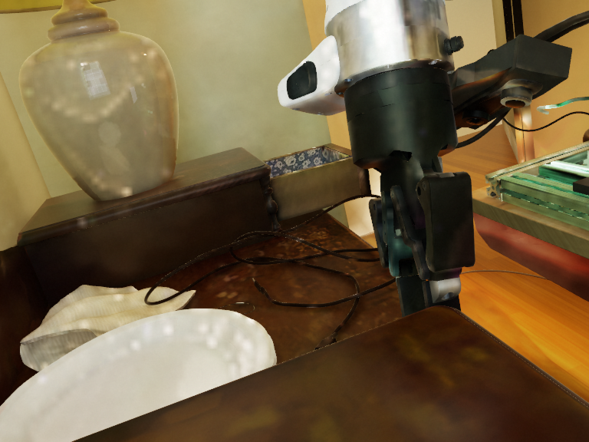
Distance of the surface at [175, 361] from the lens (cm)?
50.8 cm.
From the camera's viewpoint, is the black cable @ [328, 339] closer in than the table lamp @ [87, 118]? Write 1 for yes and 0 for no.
1
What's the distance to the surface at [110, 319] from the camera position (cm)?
61.0 cm.
